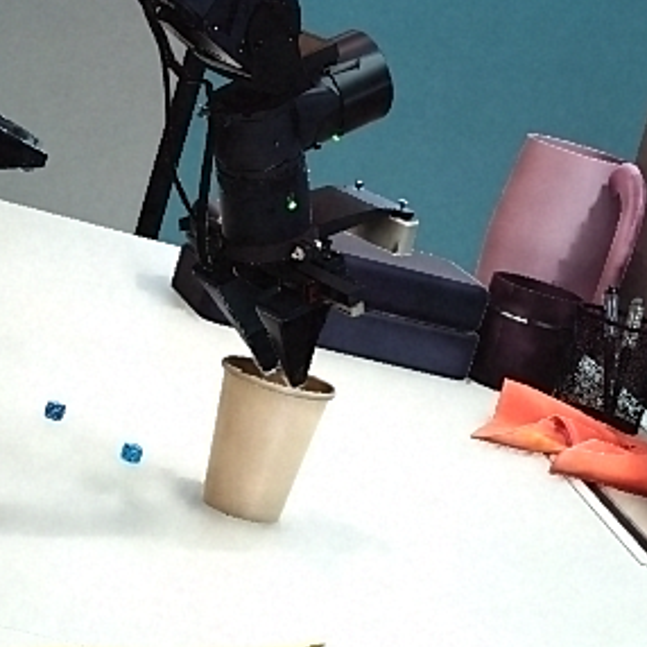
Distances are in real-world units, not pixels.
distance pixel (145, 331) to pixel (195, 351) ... 0.05m
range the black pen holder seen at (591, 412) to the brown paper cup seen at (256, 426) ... 0.77m
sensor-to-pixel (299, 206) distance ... 1.79m
